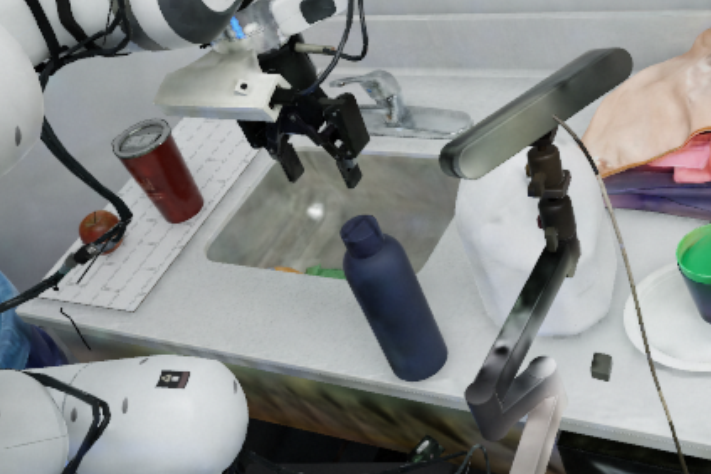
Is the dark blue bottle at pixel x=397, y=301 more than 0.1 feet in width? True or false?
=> true
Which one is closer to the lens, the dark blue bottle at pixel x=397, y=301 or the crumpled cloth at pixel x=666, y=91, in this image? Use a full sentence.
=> Of the dark blue bottle at pixel x=397, y=301 and the crumpled cloth at pixel x=666, y=91, the shallower in depth is the dark blue bottle.
